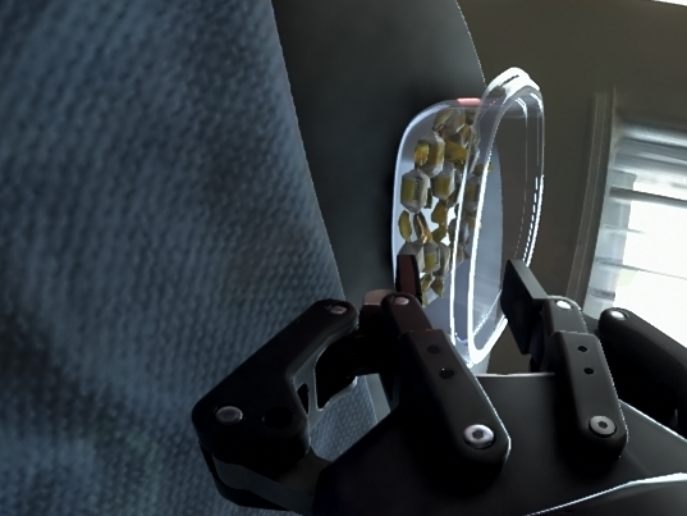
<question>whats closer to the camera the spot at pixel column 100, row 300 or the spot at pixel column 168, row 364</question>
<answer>spot at pixel column 100, row 300</answer>
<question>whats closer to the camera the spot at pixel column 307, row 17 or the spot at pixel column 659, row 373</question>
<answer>spot at pixel column 659, row 373</answer>
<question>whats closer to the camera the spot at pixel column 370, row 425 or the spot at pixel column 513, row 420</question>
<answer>spot at pixel column 513, row 420</answer>
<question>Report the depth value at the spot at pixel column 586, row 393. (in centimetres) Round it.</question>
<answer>8</answer>
